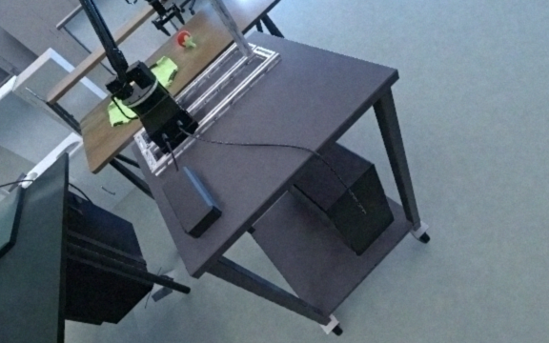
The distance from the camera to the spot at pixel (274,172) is 47 cm.
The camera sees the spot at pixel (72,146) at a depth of 173 cm.
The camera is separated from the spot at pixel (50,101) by 101 cm.
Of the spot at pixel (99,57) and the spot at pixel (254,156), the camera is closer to the spot at pixel (254,156).
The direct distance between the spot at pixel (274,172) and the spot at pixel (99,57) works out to 94 cm.
